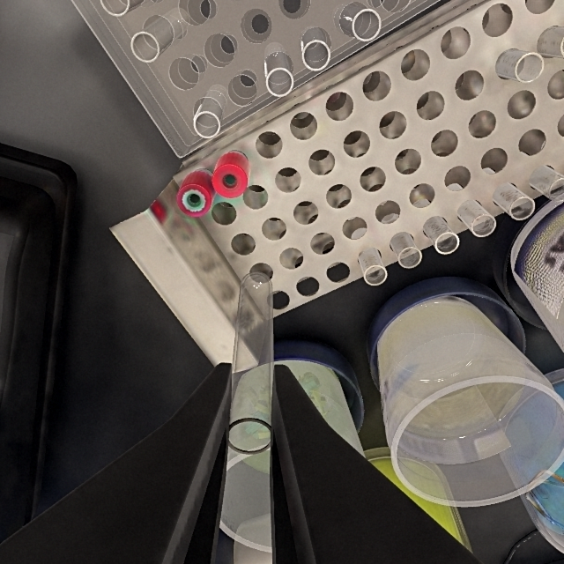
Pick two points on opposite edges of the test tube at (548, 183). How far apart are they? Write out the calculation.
Physical size ≈ 1.2 cm
Endpoints: (542, 193), (557, 171)
Apparent size = √((557 - 542)² + (193 - 171)²) = 27 px
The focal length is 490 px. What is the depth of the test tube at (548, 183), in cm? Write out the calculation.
Depth = focal length × physical size / apparent size = 490 × 1.2 / 27 = 21.8 cm
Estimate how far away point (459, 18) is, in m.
0.21
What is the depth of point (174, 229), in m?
0.22
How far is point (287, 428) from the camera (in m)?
0.08
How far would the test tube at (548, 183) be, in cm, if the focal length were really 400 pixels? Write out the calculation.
Depth = focal length × physical size / apparent size = 400 × 1.2 / 27 = 17.8 cm
